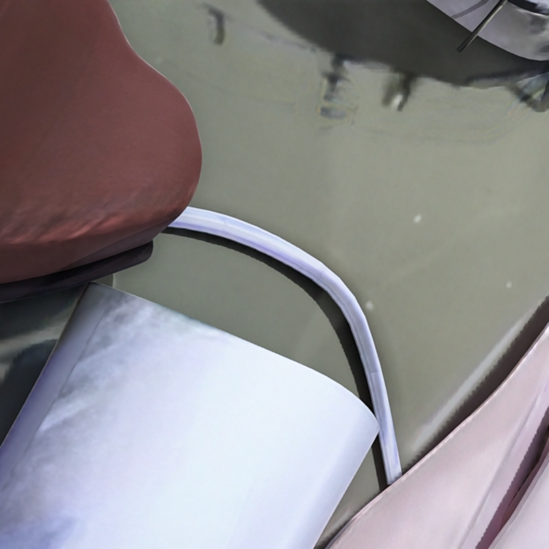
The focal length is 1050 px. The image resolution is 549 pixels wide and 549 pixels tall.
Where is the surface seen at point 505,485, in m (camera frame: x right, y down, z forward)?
(0.069, 0.063, 0.313)

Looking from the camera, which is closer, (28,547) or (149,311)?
(28,547)

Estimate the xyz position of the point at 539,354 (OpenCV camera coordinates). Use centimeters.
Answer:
(8.0, 2.4, 31.9)

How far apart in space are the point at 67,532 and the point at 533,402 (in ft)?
0.501

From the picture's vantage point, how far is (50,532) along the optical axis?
0.228m

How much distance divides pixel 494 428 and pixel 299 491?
3.35 inches

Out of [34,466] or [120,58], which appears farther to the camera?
[120,58]

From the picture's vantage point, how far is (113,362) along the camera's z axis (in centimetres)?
24.8

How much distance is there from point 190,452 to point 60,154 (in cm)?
7.5

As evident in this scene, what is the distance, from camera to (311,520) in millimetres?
252

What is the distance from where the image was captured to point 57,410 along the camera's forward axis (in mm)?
246

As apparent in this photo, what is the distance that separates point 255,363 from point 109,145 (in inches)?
2.48

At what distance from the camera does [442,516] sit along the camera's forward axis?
0.980ft

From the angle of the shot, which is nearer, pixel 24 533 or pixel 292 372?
pixel 24 533

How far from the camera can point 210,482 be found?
0.236m

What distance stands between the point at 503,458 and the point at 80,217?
145mm

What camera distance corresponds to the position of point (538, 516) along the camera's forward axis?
301 millimetres

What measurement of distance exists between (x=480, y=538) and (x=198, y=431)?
0.369ft

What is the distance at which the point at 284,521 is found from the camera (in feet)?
0.802

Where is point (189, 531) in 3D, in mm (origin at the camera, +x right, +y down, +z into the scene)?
(-19, 57, 232)

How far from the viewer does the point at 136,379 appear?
24.5cm
